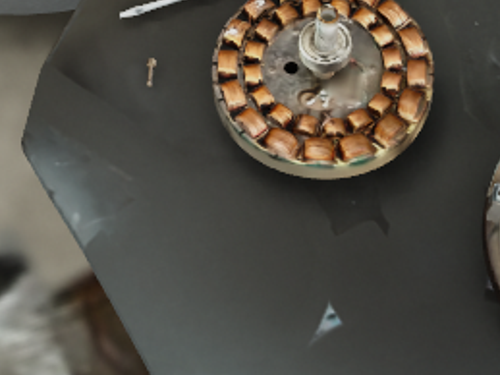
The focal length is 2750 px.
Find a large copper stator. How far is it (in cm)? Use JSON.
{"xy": [334, 109], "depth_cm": 179.3}
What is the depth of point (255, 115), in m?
1.779
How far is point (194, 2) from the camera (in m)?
1.881
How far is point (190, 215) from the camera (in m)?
1.793
